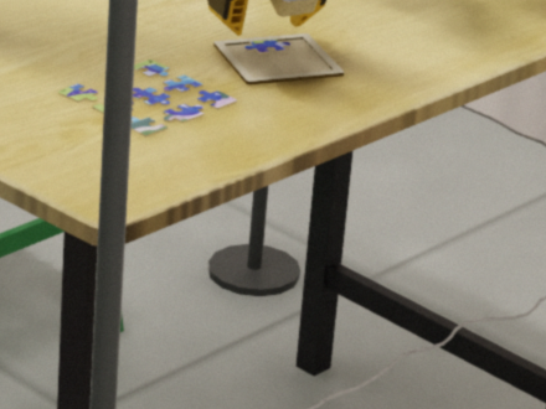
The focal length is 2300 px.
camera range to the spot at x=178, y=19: 243 cm.
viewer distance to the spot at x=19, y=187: 206 cm.
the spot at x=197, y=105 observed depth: 224 cm.
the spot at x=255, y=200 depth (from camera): 340 cm.
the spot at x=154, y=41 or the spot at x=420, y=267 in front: The spot at x=154, y=41.
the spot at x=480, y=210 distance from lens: 371 cm.
